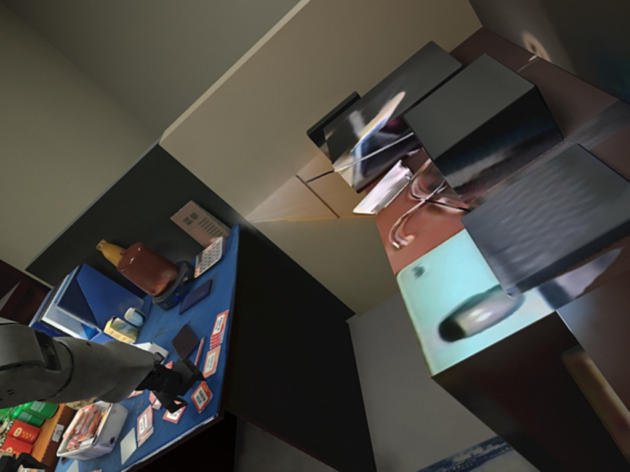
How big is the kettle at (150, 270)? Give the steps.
Actual span ≈ 21.9 cm
Opposite edges: (120, 251), (172, 285)
Span in pixels = √((172 − 120)² + (285 − 251)²) = 62 px
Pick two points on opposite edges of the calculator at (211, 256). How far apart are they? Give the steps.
Actual span ≈ 15.5 cm
Opposite edges: (195, 269), (226, 245)
Span in pixels = √((226 − 195)² + (269 − 245)²) = 39 px
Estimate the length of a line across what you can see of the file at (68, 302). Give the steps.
Actual span ≈ 10.9 cm
Opposite edges: (58, 306), (86, 298)
Span in pixels = √((86 − 58)² + (306 − 298)²) = 29 px
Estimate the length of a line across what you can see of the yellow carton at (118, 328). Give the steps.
Actual span ≈ 12.5 cm
Opposite edges: (107, 322), (136, 339)
Span in pixels = √((136 − 107)² + (339 − 322)²) = 34 px
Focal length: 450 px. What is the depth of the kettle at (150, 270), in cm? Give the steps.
Depth = focal length × actual span / span in pixels = 450 × 21.9 / 62 = 159.0 cm
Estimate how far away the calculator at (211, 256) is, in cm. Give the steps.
Depth = focal length × actual span / span in pixels = 450 × 15.5 / 39 = 178.8 cm
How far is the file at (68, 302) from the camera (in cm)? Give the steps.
Depth = focal length × actual span / span in pixels = 450 × 10.9 / 29 = 169.1 cm
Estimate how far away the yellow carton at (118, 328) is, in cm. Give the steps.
Depth = focal length × actual span / span in pixels = 450 × 12.5 / 34 = 165.4 cm
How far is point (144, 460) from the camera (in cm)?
121.4
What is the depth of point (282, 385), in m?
1.427
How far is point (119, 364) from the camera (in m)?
0.829
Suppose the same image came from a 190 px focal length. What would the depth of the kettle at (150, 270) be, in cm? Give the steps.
Depth = focal length × actual span / span in pixels = 190 × 21.9 / 62 = 67.1 cm
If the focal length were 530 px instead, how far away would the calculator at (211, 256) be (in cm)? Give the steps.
Depth = focal length × actual span / span in pixels = 530 × 15.5 / 39 = 210.6 cm
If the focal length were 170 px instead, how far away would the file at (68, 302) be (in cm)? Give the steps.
Depth = focal length × actual span / span in pixels = 170 × 10.9 / 29 = 63.9 cm
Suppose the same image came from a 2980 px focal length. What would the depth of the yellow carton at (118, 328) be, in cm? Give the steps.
Depth = focal length × actual span / span in pixels = 2980 × 12.5 / 34 = 1095.6 cm
